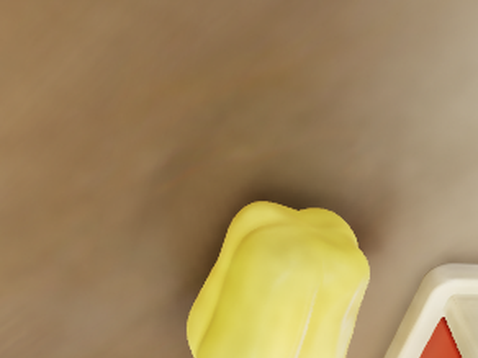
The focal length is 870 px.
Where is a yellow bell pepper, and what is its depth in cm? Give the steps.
Pixel: (259, 337)
Endpoints: (201, 288), (353, 331)
Apparent span = sqrt((353 - 201)**2 + (331 - 288)**2) = 158 px
Actual span ~ 4.6 cm
Depth = focal length * actual span / apparent span = 870 * 4.6 / 158 = 25.3 cm
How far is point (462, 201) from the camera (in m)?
0.263
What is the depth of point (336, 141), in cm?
24.4
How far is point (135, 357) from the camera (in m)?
0.307
